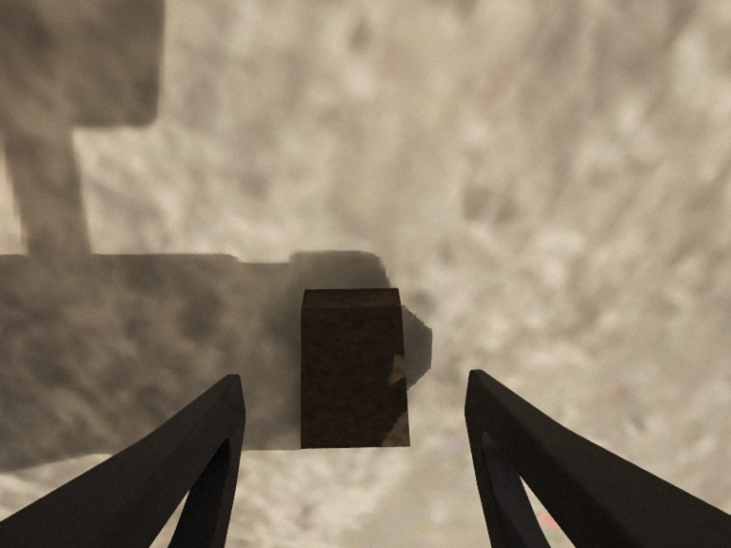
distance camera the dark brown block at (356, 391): The dark brown block at (356, 391) is at a depth of 0.130 m.
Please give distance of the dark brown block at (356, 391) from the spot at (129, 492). The straight-line distance between the dark brown block at (356, 391) and the spot at (129, 492) is 0.074 m.
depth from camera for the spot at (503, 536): The camera's distance to the spot at (503, 536) comes out to 0.092 m.
